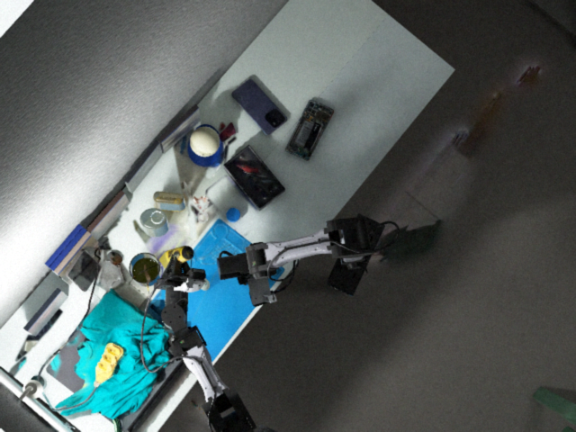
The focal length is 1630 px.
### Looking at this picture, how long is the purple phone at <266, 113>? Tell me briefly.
That's around 0.16 m.

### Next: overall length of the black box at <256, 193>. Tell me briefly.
It comes to about 0.16 m.

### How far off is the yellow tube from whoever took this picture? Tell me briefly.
The camera is 4.07 m from the yellow tube.

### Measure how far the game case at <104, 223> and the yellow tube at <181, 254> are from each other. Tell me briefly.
0.31 m or so.

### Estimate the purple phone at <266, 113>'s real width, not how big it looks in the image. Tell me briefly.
The purple phone at <266, 113>: about 0.07 m.

